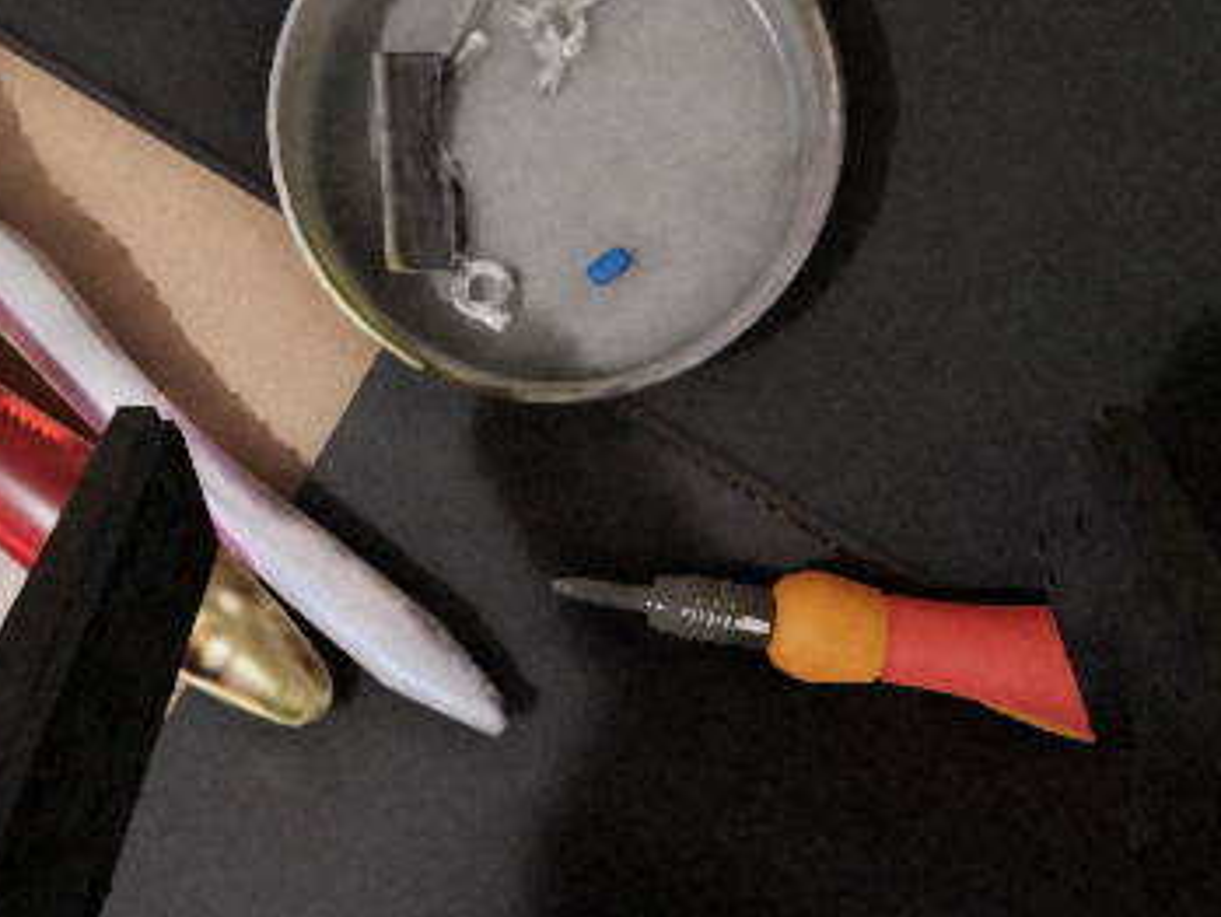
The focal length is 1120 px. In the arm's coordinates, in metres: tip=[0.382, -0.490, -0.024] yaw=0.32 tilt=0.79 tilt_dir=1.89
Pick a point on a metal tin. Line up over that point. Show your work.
Metal tin: pixel (722, 54)
Spot straight below the gripper: (620, 452)
Error right in the picture ≈ 0.017 m
Error up in the picture ≈ 0.067 m
Picture right, in the arm's axes = (cos(yaw), sin(yaw)) = (cos(0.32), sin(0.32)) = (0.949, 0.315)
Picture up, in the arm's axes = (-sin(yaw), cos(yaw)) = (-0.315, 0.949)
Move = error right · picture right + error up · picture up = 0.017 · (0.949, 0.315) + 0.067 · (-0.315, 0.949) = (-0.005, 0.069) m
Target = tip + move = (0.382, -0.490) + (-0.005, 0.069) = (0.377, -0.421) m
Length of the move = √((-0.005)² + 0.069²) = 0.069 m
Lined up before the move (within 0.02 m)? 0.069 ≥ 0.02, so no
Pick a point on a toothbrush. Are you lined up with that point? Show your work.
Toothbrush: pixel (33, 288)
Spot straight below the gripper: (620, 452)
Error right in the picture ≈ -0.090 m
Error up in the picture ≈ 0.027 m
Picture right, in the arm's axes = (cos(yaw), sin(yaw)) = (cos(0.32), sin(0.32)) = (0.949, 0.315)
Picture up, in the arm's axes = (-sin(yaw), cos(yaw)) = (-0.315, 0.949)
Move = error right · picture right + error up · picture up = -0.090 · (0.949, 0.315) + 0.027 · (-0.315, 0.949) = (-0.094, -0.003) m
Target = tip + move = (0.382, -0.490) + (-0.094, -0.003) = (0.288, -0.493) m
Length of the move = √((-0.094)² + (-0.003)²) = 0.094 m
Lined up (within 0.02 m)? 0.094 ≥ 0.02, so no
